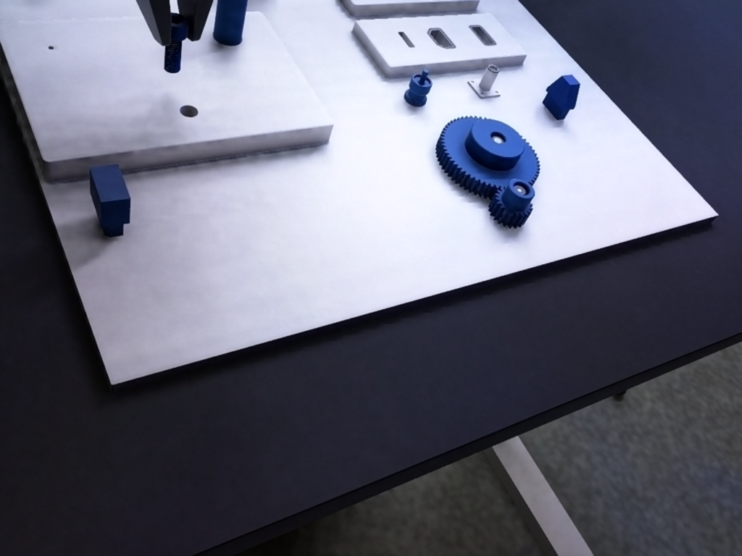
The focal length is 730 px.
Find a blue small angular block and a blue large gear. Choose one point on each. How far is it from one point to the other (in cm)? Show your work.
Blue small angular block: at (560, 94), depth ≈ 47.9 cm
Blue large gear: at (485, 170), depth ≈ 41.7 cm
Difference in the image plane ≈ 8.3 cm
Depth difference = 47.9 - 41.7 = 6.2 cm
Distance = sqrt(difference in the image plane^2 + depth difference^2) = sqrt(8.3^2 + 6.2^2) = 10.4 cm
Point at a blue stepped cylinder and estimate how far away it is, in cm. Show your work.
Position in the image: (418, 87)
Opposite edges: (412, 105), (425, 69)
Span in pixels = sqrt((425 - 412)^2 + (105 - 69)^2) = 38 px
Actual span ≈ 2.3 cm
Depth = focal length * actual span / span in pixels = 730 * 2.3 / 38 = 44.2 cm
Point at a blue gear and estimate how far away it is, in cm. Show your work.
Position in the image: (515, 207)
Opposite edges: (501, 222), (526, 181)
Span in pixels = sqrt((526 - 501)^2 + (222 - 181)^2) = 48 px
Actual span ≈ 2.6 cm
Depth = focal length * actual span / span in pixels = 730 * 2.6 / 48 = 39.5 cm
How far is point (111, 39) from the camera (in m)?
0.393
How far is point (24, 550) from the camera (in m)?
0.248
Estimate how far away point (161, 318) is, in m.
0.310
